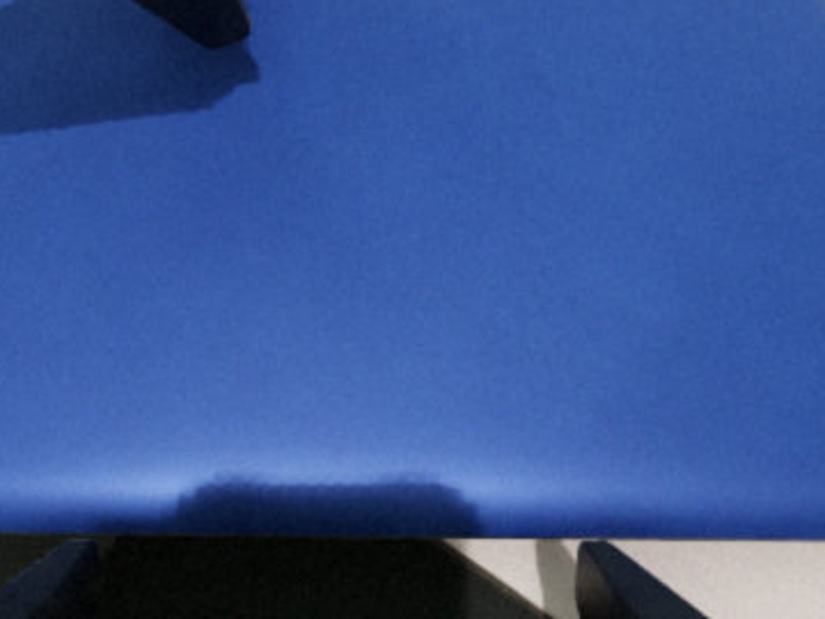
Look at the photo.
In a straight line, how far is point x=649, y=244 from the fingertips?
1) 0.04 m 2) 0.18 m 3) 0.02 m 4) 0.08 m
4
